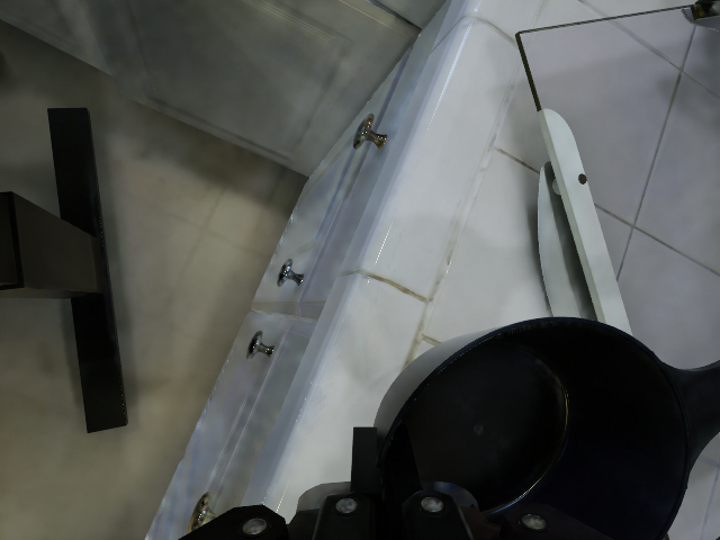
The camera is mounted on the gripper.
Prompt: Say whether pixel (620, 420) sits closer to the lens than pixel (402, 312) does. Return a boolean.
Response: true

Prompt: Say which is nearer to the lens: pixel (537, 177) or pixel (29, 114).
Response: pixel (537, 177)

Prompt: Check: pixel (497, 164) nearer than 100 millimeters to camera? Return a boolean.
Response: false

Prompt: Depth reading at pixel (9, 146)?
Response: 1003 millimeters

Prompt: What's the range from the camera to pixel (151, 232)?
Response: 1069 millimeters

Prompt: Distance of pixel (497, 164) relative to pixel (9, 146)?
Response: 1096 millimeters

